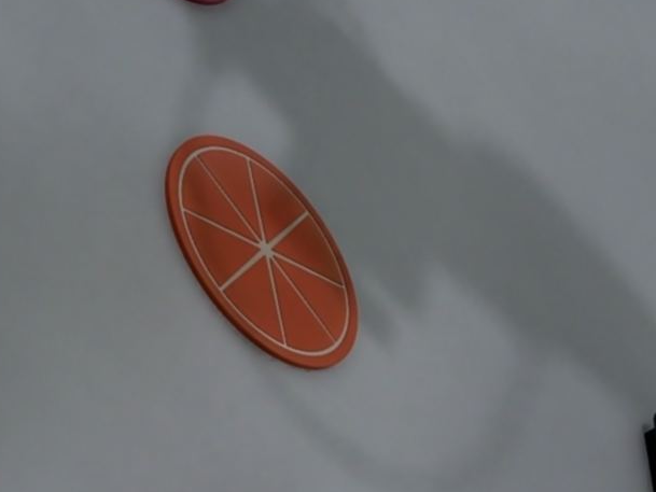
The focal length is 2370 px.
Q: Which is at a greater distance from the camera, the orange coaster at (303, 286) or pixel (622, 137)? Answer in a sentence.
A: Of the orange coaster at (303, 286) and pixel (622, 137), the camera is farther from pixel (622, 137).
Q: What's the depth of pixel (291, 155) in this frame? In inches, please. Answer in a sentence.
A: The z-distance from the camera to pixel (291, 155) is 36.9 inches.
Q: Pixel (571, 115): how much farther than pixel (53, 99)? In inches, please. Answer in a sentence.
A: Pixel (571, 115) is more remote from the camera than pixel (53, 99) by 13.6 inches.
